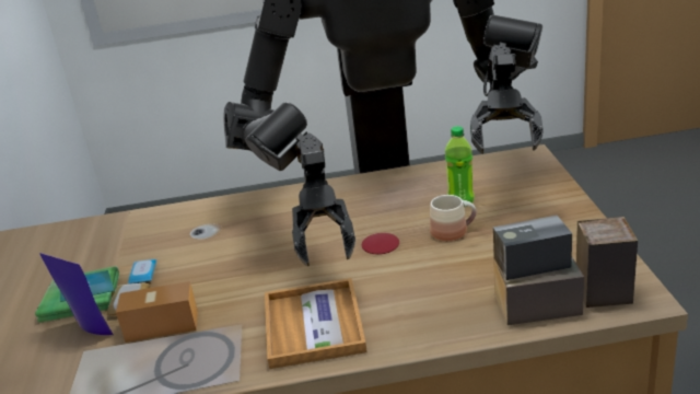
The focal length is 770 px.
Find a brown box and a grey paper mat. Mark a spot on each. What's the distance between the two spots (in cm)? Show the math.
Brown box: pixel (171, 316), depth ≈ 158.9 cm
Grey paper mat: pixel (197, 349), depth ≈ 155.4 cm
Gap in the image plane ≈ 8.6 cm
Depth gap = 158.9 − 155.4 = 3.5 cm
Total distance = √(gap in the image plane² + depth gap²) = √(8.6² + 3.5²) = 9.3 cm
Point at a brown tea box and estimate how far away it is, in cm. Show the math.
Pixel: (603, 242)
Edge pixels: (607, 218), (607, 306)
Size in the image = 306 − 218 = 88 px
Real size ≈ 17.2 cm
Depth = focal length × real size ÷ size in the image = 770 × 17.2 ÷ 88 = 150.5 cm
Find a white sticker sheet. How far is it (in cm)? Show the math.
Pixel: (326, 323)
Edge pixels: (304, 321), (337, 315)
Size in the image = √((337 − 304)² + (321 − 315)²) = 34 px
Real size ≈ 7.0 cm
Depth = focal length × real size ÷ size in the image = 770 × 7.0 ÷ 34 = 158.5 cm
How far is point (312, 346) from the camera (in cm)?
150.6
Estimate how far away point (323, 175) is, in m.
1.600
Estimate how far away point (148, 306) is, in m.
1.570
